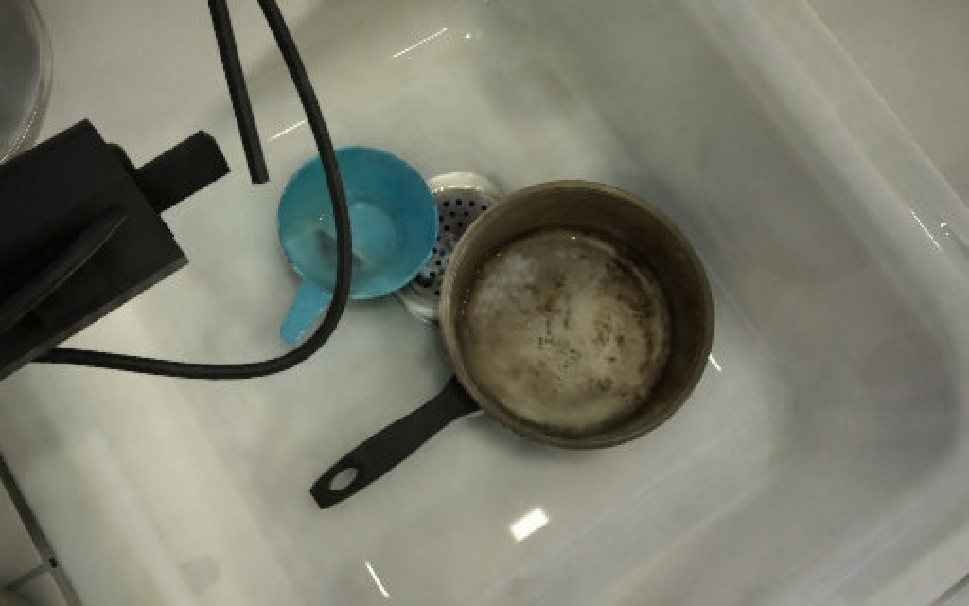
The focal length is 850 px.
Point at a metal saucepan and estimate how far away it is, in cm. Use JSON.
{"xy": [631, 317], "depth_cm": 56.3}
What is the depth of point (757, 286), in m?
0.532
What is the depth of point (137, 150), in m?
0.537
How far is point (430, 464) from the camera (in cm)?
53.2
